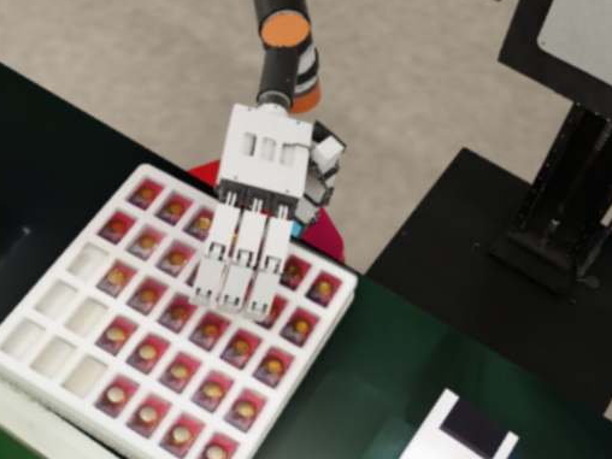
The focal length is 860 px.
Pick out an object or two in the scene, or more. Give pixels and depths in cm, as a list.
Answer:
- tray [272,423]: 111.5 cm
- small red component [121,395]: 107.8 cm
- white conveyor side rail [41,424]: 109.7 cm

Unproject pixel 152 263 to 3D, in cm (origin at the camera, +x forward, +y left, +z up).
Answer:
(118.7, 21.2, -4.7)

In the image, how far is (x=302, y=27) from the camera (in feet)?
3.781

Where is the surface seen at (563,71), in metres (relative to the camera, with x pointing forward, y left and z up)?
(1.049, -0.311, 0.191)

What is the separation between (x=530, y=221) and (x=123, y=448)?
983 millimetres

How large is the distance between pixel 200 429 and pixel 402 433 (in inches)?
10.50

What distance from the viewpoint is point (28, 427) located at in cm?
109.3

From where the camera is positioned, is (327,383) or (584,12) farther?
(327,383)

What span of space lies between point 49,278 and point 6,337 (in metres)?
0.098

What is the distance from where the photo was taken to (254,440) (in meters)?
1.061

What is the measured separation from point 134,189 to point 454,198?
803 mm

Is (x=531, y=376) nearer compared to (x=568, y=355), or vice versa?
(x=531, y=376)

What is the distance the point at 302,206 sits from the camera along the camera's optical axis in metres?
1.123

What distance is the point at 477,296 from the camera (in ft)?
5.570

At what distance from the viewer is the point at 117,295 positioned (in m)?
1.162

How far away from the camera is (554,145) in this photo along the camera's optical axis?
149.2 cm

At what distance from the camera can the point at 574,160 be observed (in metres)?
1.542
